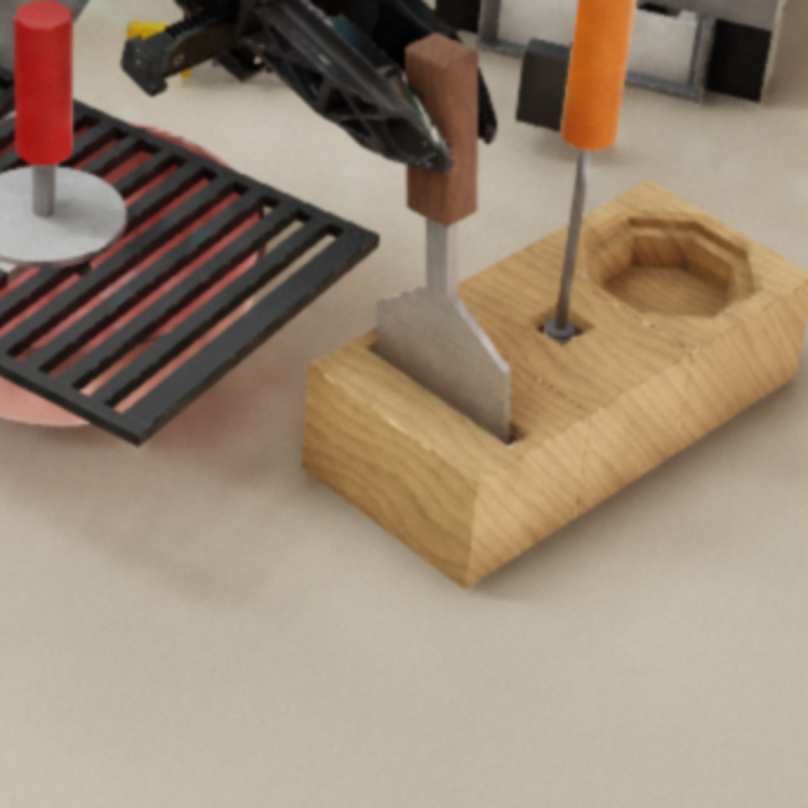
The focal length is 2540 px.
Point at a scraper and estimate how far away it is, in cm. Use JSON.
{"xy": [441, 349], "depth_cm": 76.3}
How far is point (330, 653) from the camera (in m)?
0.735
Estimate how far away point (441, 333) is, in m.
0.760
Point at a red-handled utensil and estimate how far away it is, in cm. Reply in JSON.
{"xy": [90, 210], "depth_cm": 80.3}
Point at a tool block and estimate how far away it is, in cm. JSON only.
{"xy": [679, 361], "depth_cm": 79.1}
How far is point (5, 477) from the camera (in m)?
0.791
